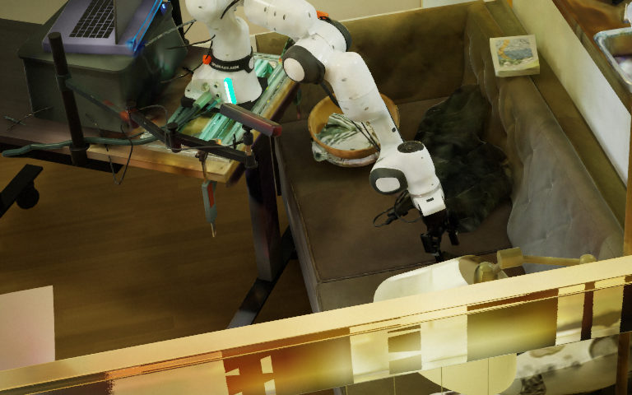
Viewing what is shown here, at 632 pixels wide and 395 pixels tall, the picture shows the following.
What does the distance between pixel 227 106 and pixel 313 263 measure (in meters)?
0.745

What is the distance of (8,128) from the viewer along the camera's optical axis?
11.953 feet

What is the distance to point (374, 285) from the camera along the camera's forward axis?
344.9 centimetres

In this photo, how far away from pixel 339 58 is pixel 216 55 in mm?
425

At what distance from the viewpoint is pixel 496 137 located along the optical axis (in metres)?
3.854

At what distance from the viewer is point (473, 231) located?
359.1 centimetres

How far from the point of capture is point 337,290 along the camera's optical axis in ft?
11.313

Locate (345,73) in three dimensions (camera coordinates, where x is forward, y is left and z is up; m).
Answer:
(3.236, -0.076, 0.322)

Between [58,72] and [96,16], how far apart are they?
1.040 ft

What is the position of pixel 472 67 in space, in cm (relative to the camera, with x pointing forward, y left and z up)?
(402.7, -50.7, 42.2)

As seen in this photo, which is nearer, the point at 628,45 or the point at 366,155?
the point at 628,45

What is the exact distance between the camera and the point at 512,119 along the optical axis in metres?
3.683

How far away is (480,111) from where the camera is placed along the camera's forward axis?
3.919m

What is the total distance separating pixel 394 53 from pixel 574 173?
3.151ft

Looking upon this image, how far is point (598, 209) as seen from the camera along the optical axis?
10.401ft

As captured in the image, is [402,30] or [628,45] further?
[402,30]
